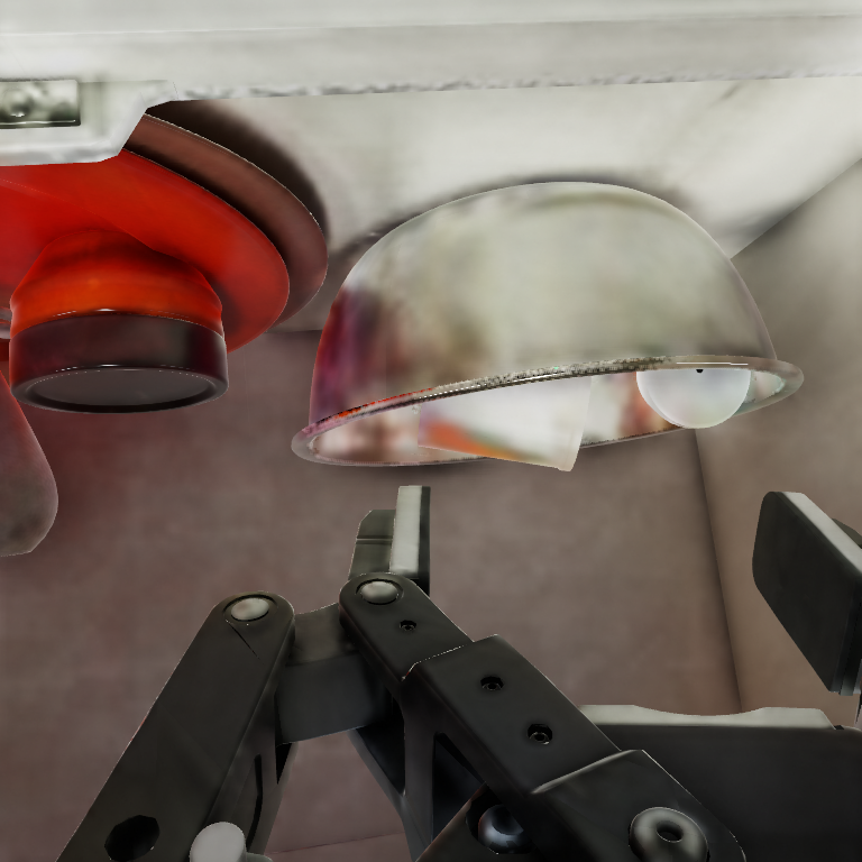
Q: You're trying to reach the spot at pixel x=201, y=541. Move left or right? Answer in a sentence.
A: In this image, the spot at pixel x=201, y=541 sits on the gripper's left.
Q: For a student exercise: find the displacement, in the gripper frame, from the fingertips to the small red pot at x=127, y=282. Answer in a sentence.
A: The fingertips will meet the small red pot at x=127, y=282 after a gripper-frame move of 5 inches to the left, 2 inches up and 3 inches forward.
Q: How far should the hand move laterally to line up with the black lid at x=53, y=361? Answer in a sentence.
A: The arm's lateral step to align the jaws with the black lid at x=53, y=361 is 6 inches to the left.
